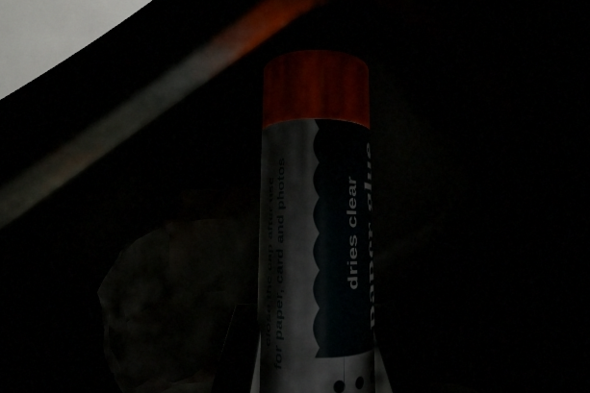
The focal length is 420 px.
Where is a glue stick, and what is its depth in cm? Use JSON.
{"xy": [296, 385], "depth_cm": 8.4}
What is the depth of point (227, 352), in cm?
8.5
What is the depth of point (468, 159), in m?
0.154
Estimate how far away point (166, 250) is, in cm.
11.1
